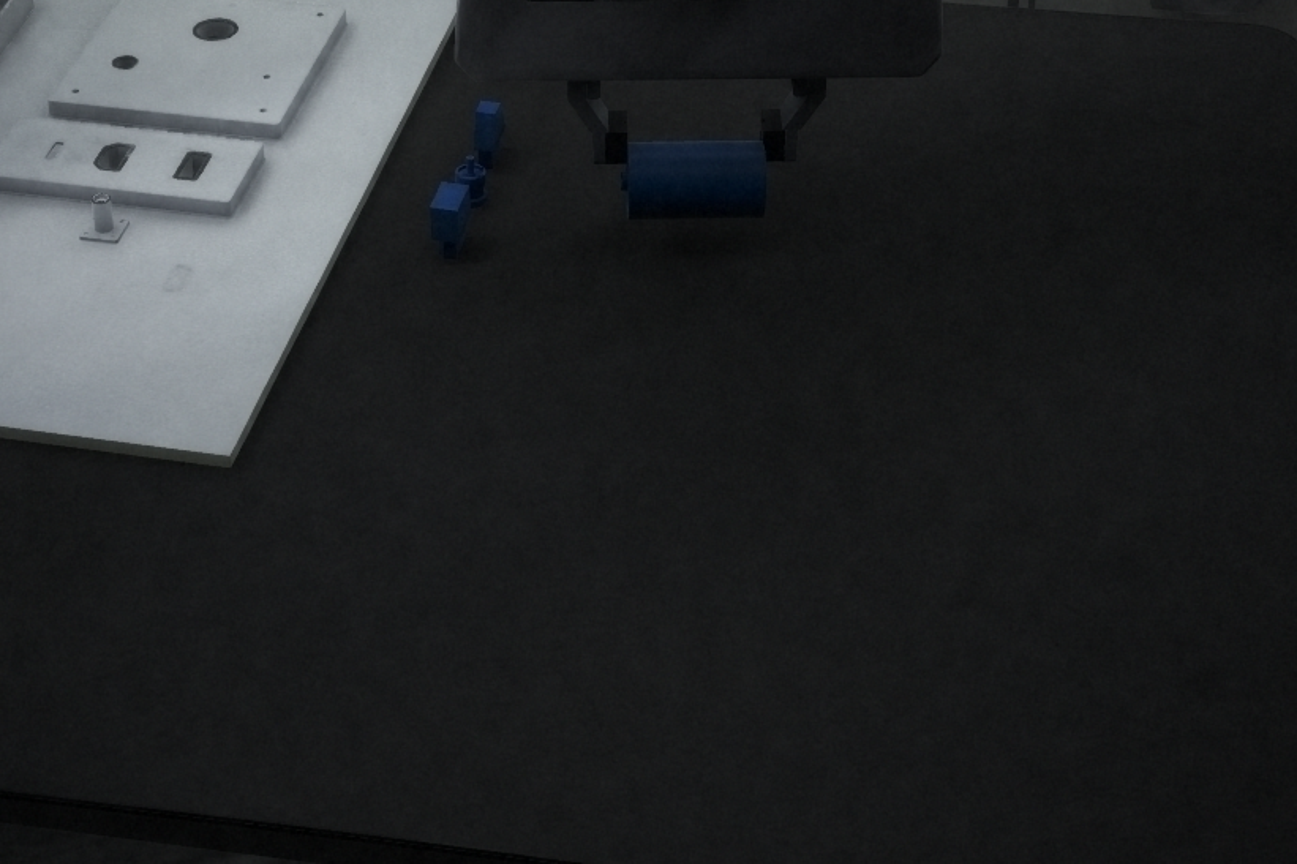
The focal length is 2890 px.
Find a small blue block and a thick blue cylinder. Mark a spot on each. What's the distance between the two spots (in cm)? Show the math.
Small blue block: pixel (488, 117), depth ≈ 128.4 cm
Thick blue cylinder: pixel (684, 168), depth ≈ 121.2 cm
Gap in the image plane ≈ 8.7 cm
Depth gap = 128.4 - 121.2 = 7.2 cm
Straight-line distance = √(gap in the image plane² + depth gap²) = √(8.7² + 7.2²) = 11.3 cm
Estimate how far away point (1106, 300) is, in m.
1.202
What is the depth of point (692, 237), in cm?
124.7
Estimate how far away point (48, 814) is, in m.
0.995
